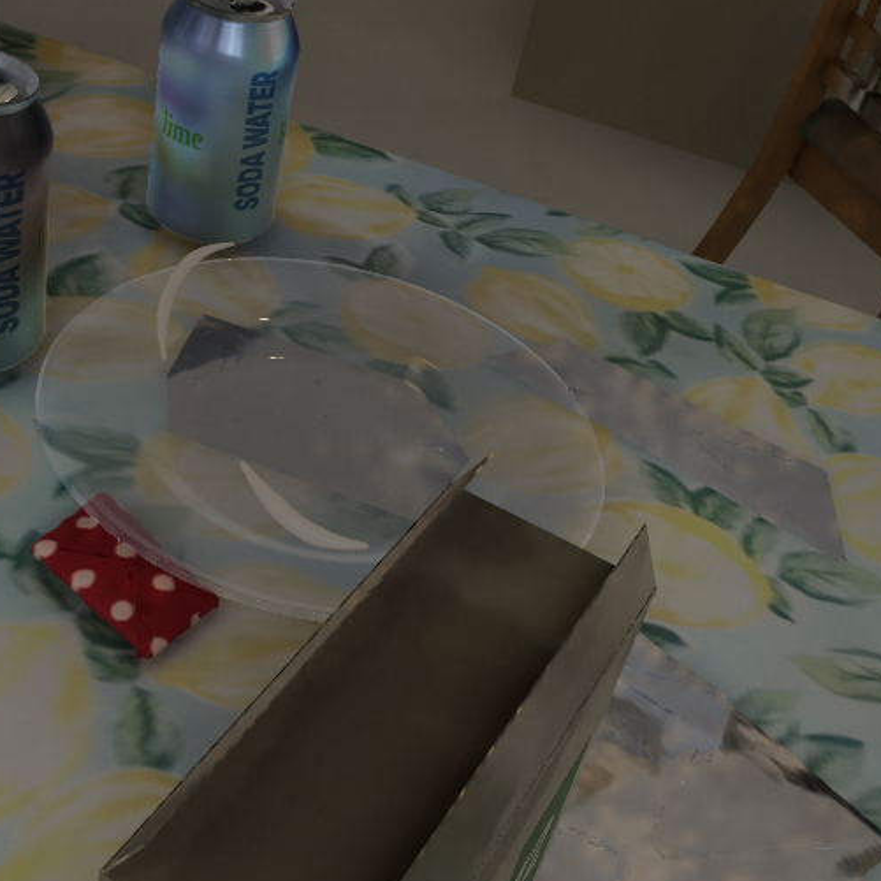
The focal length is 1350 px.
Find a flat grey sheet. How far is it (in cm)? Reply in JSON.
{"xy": [720, 449], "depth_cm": 63.2}
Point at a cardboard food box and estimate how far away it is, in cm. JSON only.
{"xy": [294, 876], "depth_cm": 23.2}
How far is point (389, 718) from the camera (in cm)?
26.3
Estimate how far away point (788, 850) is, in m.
0.453
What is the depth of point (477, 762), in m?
0.259
